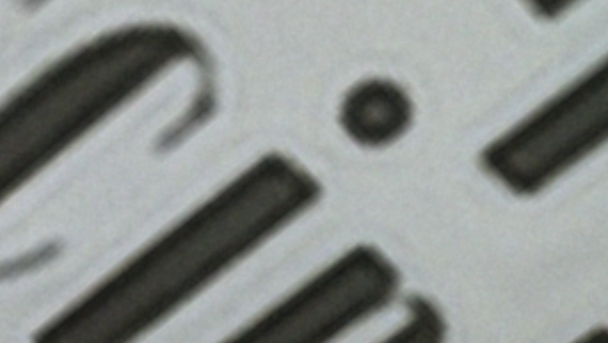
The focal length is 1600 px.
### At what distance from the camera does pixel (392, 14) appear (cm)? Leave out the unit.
9.7

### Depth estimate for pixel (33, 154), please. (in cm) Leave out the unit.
9.9

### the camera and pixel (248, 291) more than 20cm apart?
No.

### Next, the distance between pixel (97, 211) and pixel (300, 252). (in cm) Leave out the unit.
1.3

